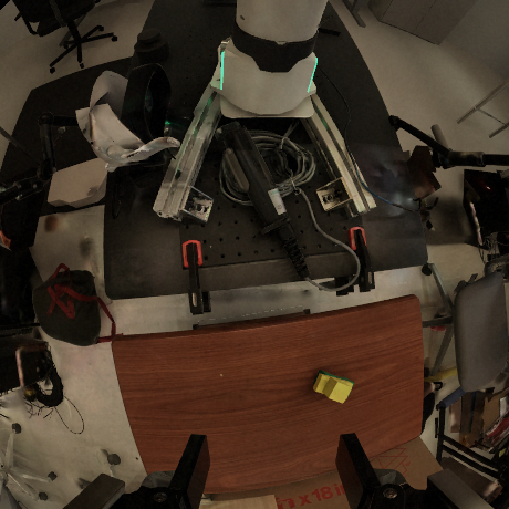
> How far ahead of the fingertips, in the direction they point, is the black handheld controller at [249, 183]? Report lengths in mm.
Something like 252 mm.
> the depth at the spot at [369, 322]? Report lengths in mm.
Looks like 436 mm.
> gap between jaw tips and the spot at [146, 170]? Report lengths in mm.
373 mm in a straight line.
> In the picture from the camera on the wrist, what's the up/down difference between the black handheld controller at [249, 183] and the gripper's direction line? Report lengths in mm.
Estimate: 197 mm up.
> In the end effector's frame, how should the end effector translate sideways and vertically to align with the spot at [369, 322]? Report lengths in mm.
Move the gripper 184 mm right and 28 mm down.
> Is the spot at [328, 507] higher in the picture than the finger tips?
No.
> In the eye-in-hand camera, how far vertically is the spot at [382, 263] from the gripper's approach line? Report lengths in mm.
Move 80 mm up.
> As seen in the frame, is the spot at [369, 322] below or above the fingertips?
The spot at [369, 322] appears above the fingertips in the frame.
